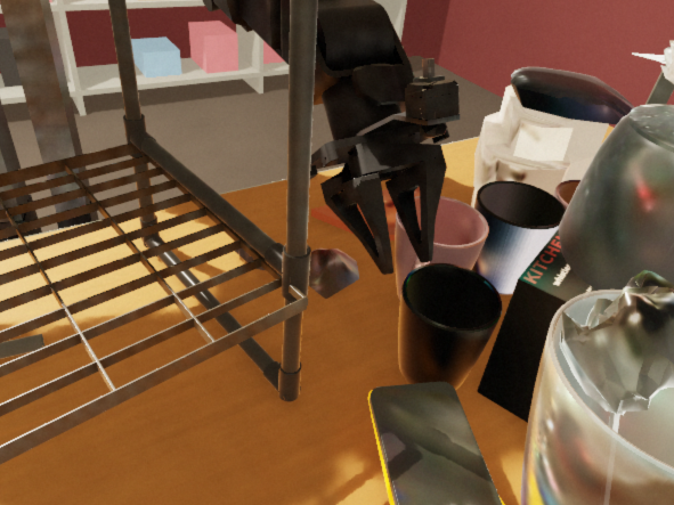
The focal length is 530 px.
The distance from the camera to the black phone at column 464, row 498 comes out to 35.6 cm.
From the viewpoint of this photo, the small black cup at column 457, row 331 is 40.0 cm away.
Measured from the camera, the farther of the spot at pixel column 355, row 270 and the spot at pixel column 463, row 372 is the spot at pixel column 355, row 270.
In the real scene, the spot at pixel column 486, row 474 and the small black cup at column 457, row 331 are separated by 10.0 cm, point to point.
